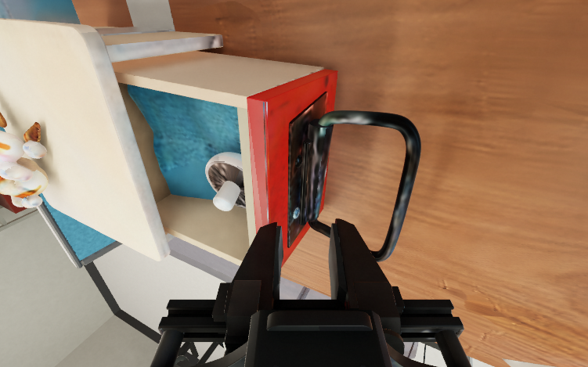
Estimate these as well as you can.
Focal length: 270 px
The estimated distance from the surface at (353, 37) to the surface at (48, 73) is 17 cm.
Between the surface at (524, 291) and the surface at (48, 73), the more distant from the lens is the surface at (524, 291).
Of the pair the surface at (492, 307) and the surface at (432, 33), the one farther out is the surface at (492, 307).
